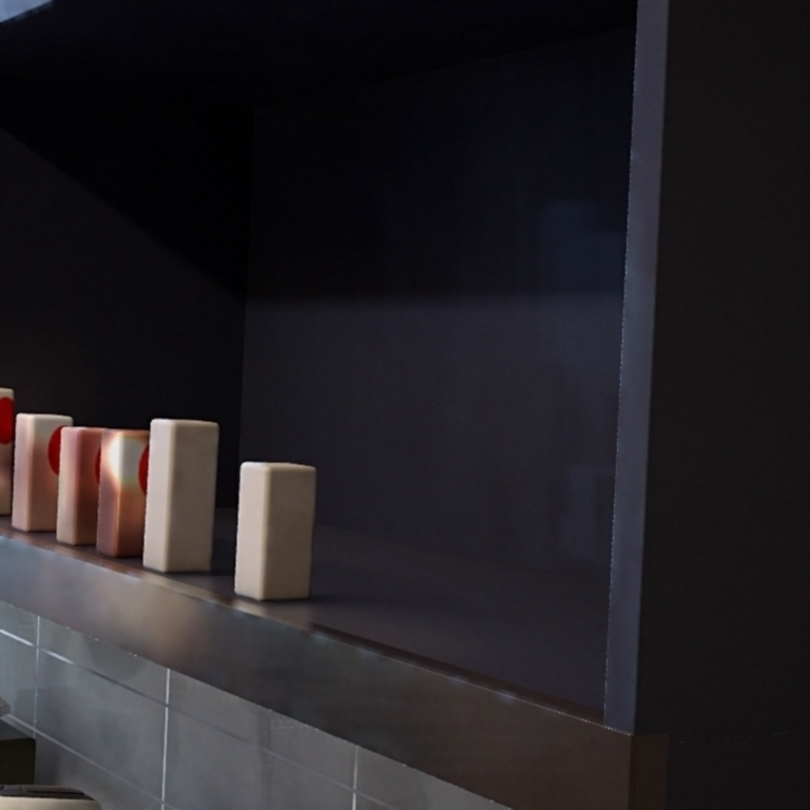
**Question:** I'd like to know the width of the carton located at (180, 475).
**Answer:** about 4.6 centimetres

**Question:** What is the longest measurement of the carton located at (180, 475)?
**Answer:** about 9.9 centimetres

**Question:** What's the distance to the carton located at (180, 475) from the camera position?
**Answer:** about 112.5 centimetres

